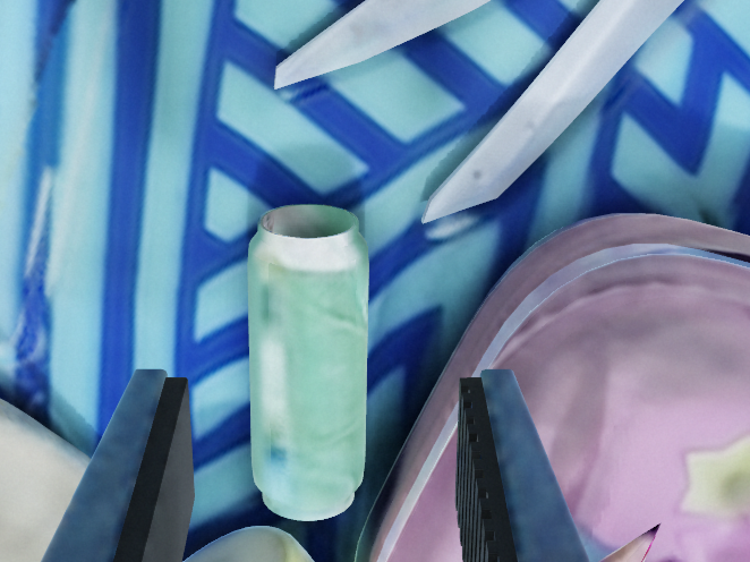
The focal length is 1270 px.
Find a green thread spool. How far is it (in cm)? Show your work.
Location: (327, 417)
Edges: (308, 203), (308, 520)
Span in pixels = 520 - 203 = 317 px
Physical span ≈ 5.9 cm
Depth = focal length * physical span / span in pixels = 1270 * 5.9 / 317 = 23.6 cm
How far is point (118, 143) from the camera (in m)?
0.225
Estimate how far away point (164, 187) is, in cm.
22.9
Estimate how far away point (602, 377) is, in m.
0.203
